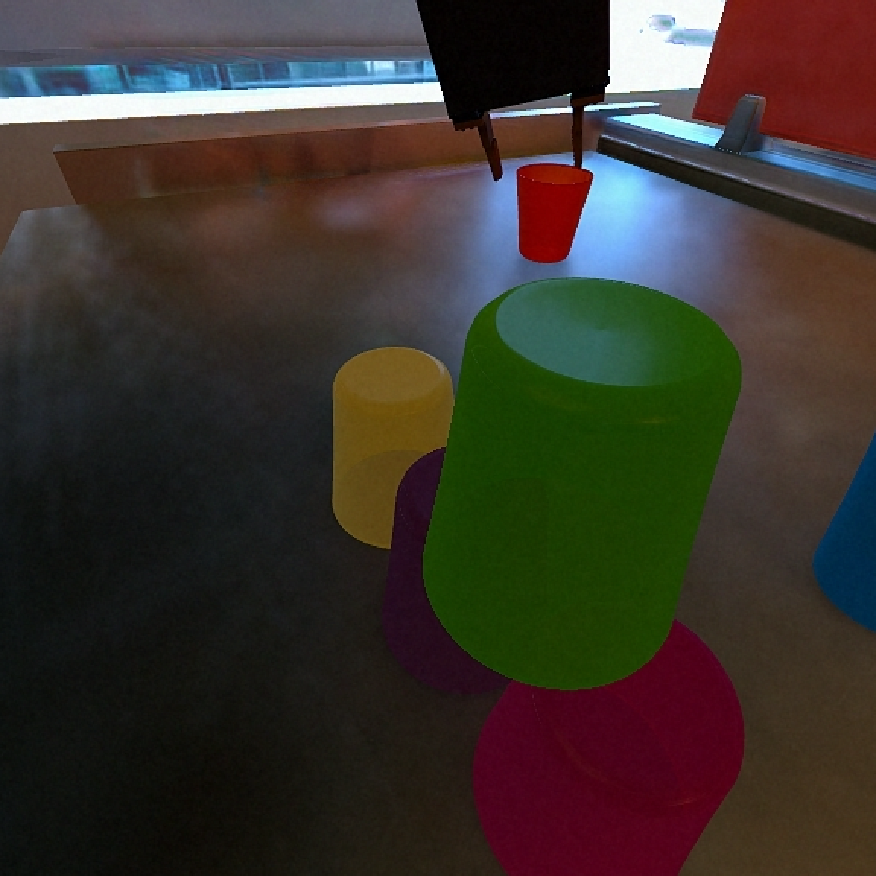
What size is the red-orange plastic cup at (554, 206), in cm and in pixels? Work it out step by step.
Real size ≈ 10.8 cm
Edge pixels: (554, 163), (554, 263)
Size in pixels = 263 - 163 = 100 px
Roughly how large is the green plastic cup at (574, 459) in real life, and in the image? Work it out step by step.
Real size ≈ 10.2 cm
Edge pixels: (511, 677), (627, 283)
Size in pixels = √((627 - 511)² + (677 - 283)²) = 411 px
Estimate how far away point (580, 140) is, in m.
0.462
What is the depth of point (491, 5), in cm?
38.0
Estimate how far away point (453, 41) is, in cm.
40.5
